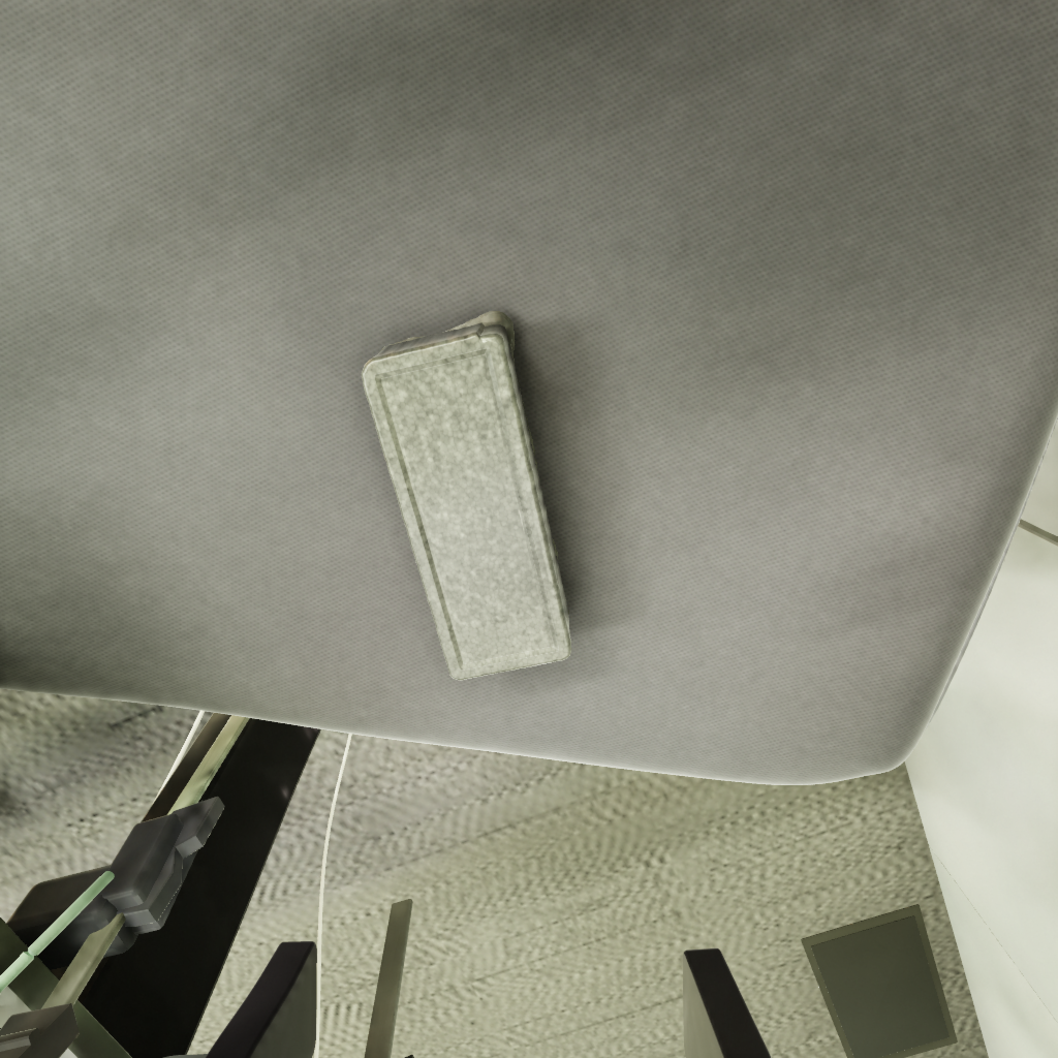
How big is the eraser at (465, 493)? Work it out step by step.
Real size ≈ 12.7 cm
Opposite edges: (434, 334), (500, 672)
Size in pixels = √((500 - 434)² + (672 - 334)²) = 344 px
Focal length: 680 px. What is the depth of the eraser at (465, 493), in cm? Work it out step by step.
Depth = focal length × real size / size in pixels = 680 × 12.7 / 344 = 25.1 cm
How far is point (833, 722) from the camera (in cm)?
30.2
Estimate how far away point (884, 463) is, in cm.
25.9
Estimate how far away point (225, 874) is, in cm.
50.3
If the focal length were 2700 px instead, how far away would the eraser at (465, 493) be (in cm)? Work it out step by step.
Depth = focal length × real size / size in pixels = 2700 × 12.7 / 344 = 99.7 cm
